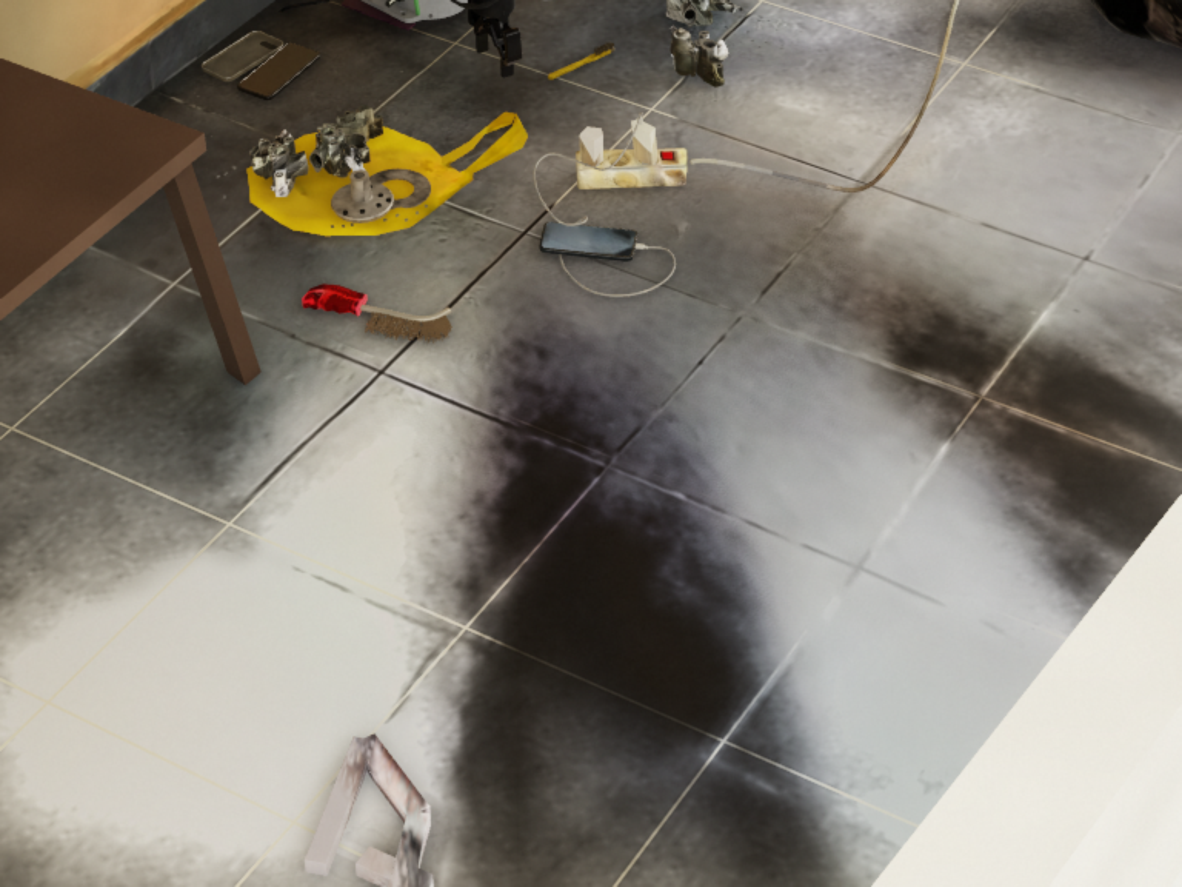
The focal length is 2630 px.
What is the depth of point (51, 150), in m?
3.849
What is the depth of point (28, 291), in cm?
363.8
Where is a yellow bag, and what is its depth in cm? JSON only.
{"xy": [391, 153], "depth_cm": 462.2}
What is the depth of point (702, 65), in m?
4.772
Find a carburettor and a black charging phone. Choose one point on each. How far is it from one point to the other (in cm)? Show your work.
Carburettor: at (704, 62), depth ≈ 476.3 cm
Black charging phone: at (584, 242), depth ≈ 441.1 cm
Gap in the image plane ≈ 41.4 cm
Depth gap = 476.3 − 441.1 = 35.2 cm
Straight-line distance = √(gap in the image plane² + depth gap²) = √(41.4² + 35.2²) = 54.3 cm
